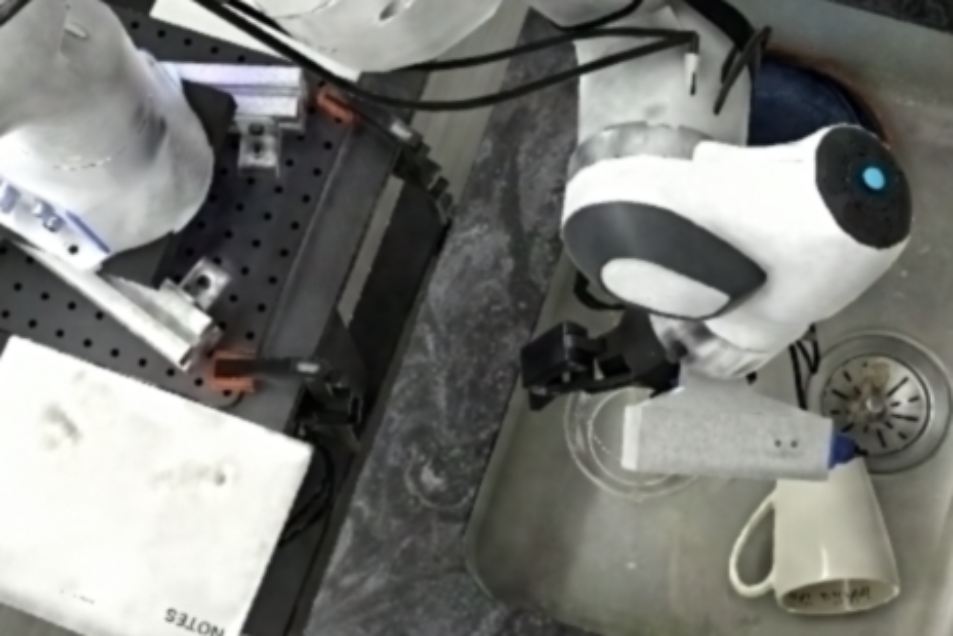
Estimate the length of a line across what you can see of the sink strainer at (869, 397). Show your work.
Real span ≈ 8.3 cm
Endpoints: (834, 374), (920, 431)
Span in the image = √((920 - 834)² + (431 - 374)²) = 103 px
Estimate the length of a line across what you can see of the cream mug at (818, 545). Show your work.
Real span ≈ 12.2 cm
Endpoints: (729, 571), (885, 526)
Span in the image = √((885 - 729)² + (571 - 526)²) = 162 px
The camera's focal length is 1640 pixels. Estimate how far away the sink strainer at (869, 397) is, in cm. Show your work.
Distance = focal length × real span / span in the image = 1640 × 8.3 / 103 = 132.2 cm
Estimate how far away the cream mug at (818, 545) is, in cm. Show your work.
Distance = focal length × real span / span in the image = 1640 × 12.2 / 162 = 123.5 cm
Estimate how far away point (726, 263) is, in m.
0.858
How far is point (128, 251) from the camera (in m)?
1.308
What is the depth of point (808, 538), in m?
1.228
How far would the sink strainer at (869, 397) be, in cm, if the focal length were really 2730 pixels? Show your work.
Distance = focal length × real span / span in the image = 2730 × 8.3 / 103 = 220.0 cm
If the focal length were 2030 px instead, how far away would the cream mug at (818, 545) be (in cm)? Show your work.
Distance = focal length × real span / span in the image = 2030 × 12.2 / 162 = 152.9 cm
